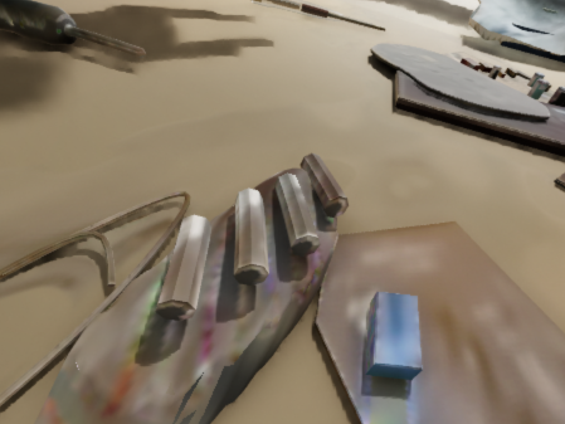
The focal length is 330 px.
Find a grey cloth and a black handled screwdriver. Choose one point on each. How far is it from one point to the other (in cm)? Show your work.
Grey cloth: pixel (511, 6), depth ≈ 36.6 cm
Black handled screwdriver: pixel (29, 20), depth ≈ 17.0 cm
Offset across the image ≈ 41.1 cm
Depth offset = 36.6 − 17.0 = 19.6 cm
Straight-line distance = √(offset across the image² + depth offset²) = √(41.1² + 19.6²) = 45.5 cm
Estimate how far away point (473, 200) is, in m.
0.137
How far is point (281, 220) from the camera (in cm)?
9.3
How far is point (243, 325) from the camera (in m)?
0.073
